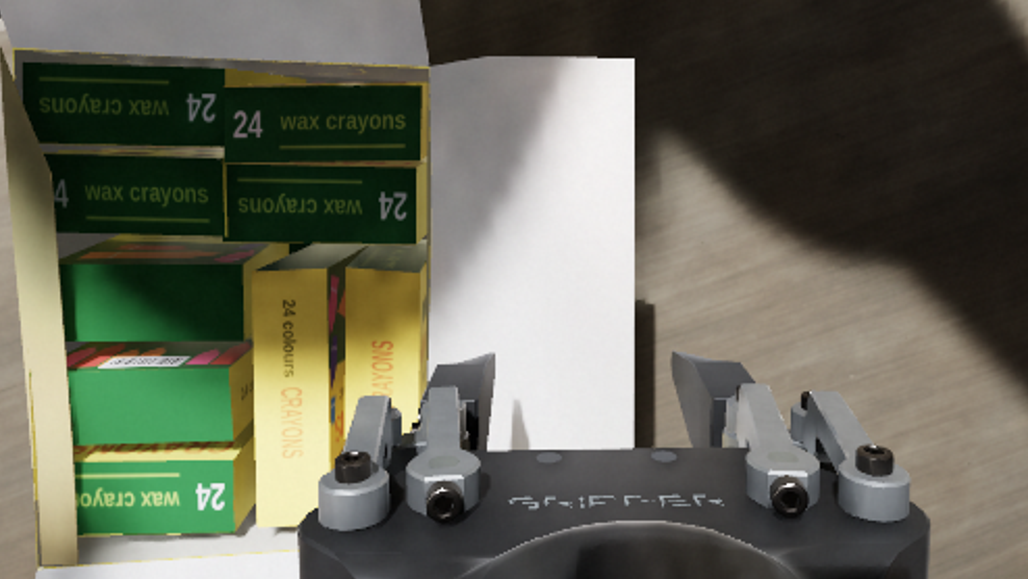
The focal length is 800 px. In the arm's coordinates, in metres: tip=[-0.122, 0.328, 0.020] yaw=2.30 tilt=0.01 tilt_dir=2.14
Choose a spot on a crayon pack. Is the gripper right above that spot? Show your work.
Crayon pack: at (190, 119)
Spot straight below the gripper: (581, 347)
Offset right in the picture ≈ -0.135 m
Offset up in the picture ≈ 0.070 m
Picture right, in the arm's axes = (cos(yaw), sin(yaw)) = (cos(2.30), sin(2.30)) = (-0.666, 0.746)
Picture up, in the arm's axes = (-sin(yaw), cos(yaw)) = (-0.746, -0.666)
Move = offset right × picture right + offset up × picture up = -0.135 × (-0.666, 0.746) + 0.070 × (-0.746, -0.666) = (0.038, -0.147) m
New position = tip + move = (-0.122, 0.328) + (0.038, -0.147) = (-0.084, 0.181) m
Length of the move = √(0.038² + (-0.147)²) = 0.152 m
Lined up (within 0.02 m)? 0.152 ≥ 0.02, so no
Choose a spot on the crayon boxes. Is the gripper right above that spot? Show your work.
Crayon boxes: at (329, 138)
Spot straight below the gripper: (581, 347)
Offset right in the picture ≈ -0.086 m
Offset up in the picture ≈ 0.063 m
Picture right, in the arm's axes = (cos(yaw), sin(yaw)) = (cos(2.30), sin(2.30)) = (-0.666, 0.746)
Picture up, in the arm's axes = (-sin(yaw), cos(yaw)) = (-0.746, -0.666)
Move = offset right × picture right + offset up × picture up = -0.086 × (-0.666, 0.746) + 0.063 × (-0.746, -0.666) = (0.010, -0.106) m
New position = tip + move = (-0.122, 0.328) + (0.010, -0.106) = (-0.112, 0.222) m
Length of the move = √(0.010² + (-0.106)²) = 0.106 m
Lined up (within 0.02 m)? 0.106 ≥ 0.02, so no
